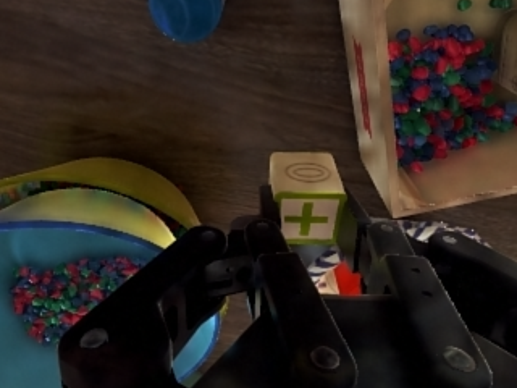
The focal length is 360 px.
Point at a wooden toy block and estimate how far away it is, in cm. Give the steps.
Pixel: (323, 201)
Endpoints: (307, 151), (307, 244)
Size in pixels = 244 − 151 = 93 px
Physical size ≈ 4.1 cm
Depth = focal length × physical size ÷ size in pixels = 360 × 4.1 ÷ 93 = 15.9 cm
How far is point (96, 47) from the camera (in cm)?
21.3
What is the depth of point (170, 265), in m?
0.101
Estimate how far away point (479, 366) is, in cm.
6.6
